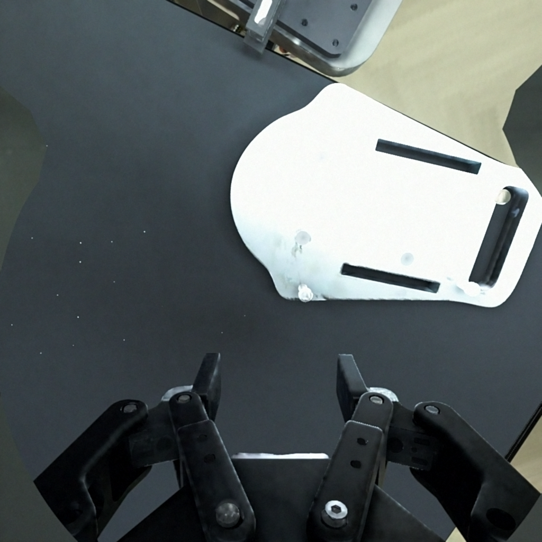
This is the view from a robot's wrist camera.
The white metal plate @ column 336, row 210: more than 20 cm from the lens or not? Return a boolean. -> true
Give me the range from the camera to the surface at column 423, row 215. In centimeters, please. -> 33.3 cm
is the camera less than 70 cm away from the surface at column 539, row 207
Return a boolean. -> true
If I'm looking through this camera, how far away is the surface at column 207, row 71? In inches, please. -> 12.4 in
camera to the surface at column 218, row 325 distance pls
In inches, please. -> 14.8 in
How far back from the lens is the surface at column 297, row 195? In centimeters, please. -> 32.4 cm
